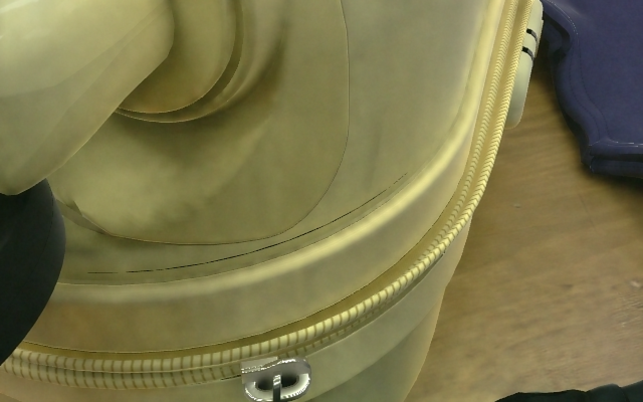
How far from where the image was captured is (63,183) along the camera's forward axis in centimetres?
11.6

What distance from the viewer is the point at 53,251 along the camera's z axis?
0.275ft

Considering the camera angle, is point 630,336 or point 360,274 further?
point 630,336

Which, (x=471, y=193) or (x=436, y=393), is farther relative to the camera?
(x=436, y=393)

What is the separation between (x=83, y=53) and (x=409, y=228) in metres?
0.09

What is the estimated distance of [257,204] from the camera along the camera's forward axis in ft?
0.38

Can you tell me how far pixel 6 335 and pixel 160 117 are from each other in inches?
1.68

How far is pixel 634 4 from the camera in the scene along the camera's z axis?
1.442 feet

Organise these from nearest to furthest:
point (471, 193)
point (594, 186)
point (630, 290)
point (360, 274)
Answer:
1. point (360, 274)
2. point (471, 193)
3. point (630, 290)
4. point (594, 186)

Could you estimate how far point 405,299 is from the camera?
0.15 metres

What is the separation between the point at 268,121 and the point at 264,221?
0.02m

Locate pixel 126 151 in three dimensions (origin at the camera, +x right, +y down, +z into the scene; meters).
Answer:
(-0.034, -0.009, 0.116)

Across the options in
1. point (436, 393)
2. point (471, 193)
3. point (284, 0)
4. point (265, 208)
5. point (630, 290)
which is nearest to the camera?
point (284, 0)

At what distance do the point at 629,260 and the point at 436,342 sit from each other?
105 millimetres

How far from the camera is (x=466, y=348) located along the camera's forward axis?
0.912 ft

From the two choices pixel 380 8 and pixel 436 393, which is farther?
pixel 436 393

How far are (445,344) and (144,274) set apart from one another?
185 mm

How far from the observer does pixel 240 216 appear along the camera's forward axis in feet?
0.38

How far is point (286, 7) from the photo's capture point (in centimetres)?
9.5

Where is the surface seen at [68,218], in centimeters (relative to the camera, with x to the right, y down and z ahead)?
(-4.4, 0.3, 11.5)

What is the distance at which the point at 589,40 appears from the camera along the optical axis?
40.7 cm

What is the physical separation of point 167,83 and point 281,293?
49 millimetres

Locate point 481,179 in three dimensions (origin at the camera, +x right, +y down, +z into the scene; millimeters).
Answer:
(41, -5, 170)
